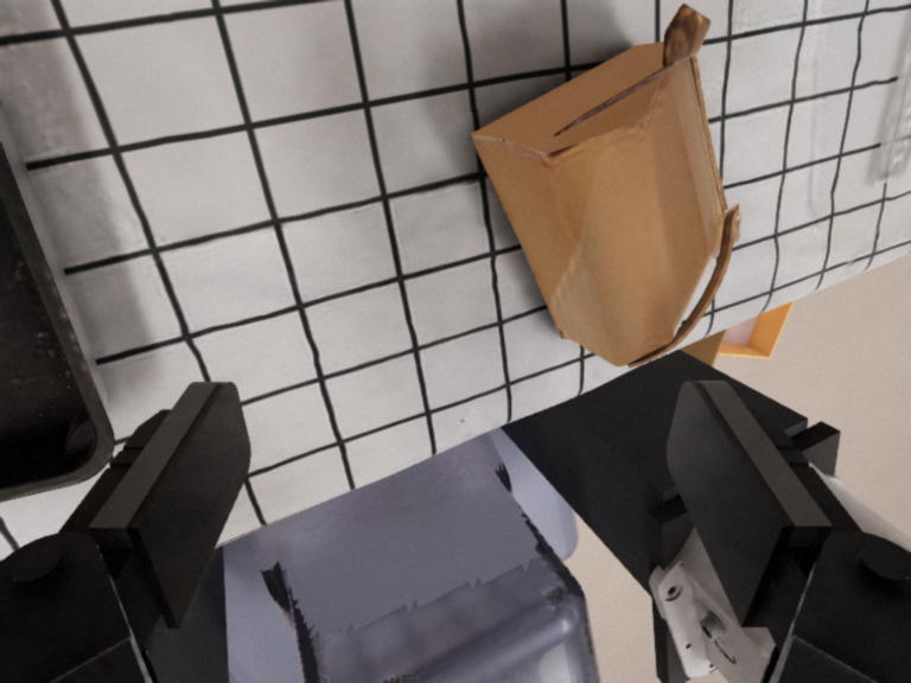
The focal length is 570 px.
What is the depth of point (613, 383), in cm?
53.7
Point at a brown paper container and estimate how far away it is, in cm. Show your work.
Pixel: (624, 292)
Endpoints: (587, 71), (699, 321)
Span in pixels = √((699 - 587)² + (321 - 71)²) = 274 px
Physical span ≈ 12.2 cm
Depth = focal length × physical span / span in pixels = 570 × 12.2 / 274 = 25.4 cm
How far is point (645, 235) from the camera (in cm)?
22.5
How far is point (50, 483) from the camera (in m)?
0.208
